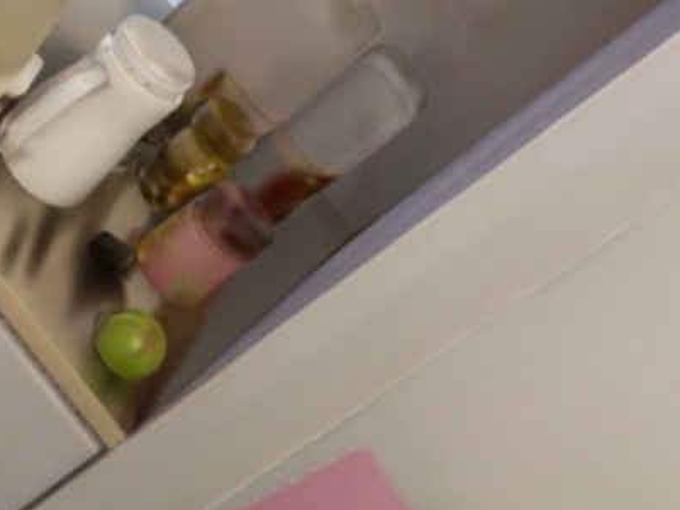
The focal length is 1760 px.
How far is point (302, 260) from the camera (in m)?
1.361
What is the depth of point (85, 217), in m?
1.194
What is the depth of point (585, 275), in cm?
92.9
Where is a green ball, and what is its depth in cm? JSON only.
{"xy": [134, 339], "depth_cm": 109.8}
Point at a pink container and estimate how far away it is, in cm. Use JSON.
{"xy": [189, 253], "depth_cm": 117.7}
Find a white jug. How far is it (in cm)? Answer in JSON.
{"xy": [58, 158], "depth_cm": 114.2}
